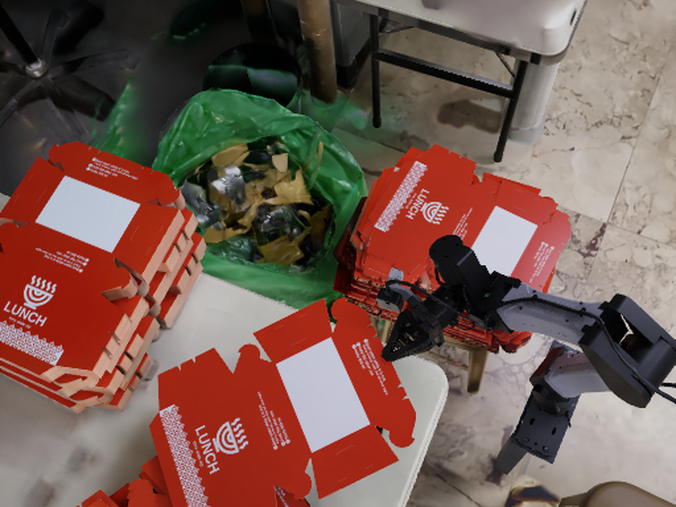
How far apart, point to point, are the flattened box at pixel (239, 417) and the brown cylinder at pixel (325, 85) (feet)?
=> 4.7
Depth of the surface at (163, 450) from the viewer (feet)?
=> 4.1
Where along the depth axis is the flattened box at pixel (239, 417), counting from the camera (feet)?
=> 4.1
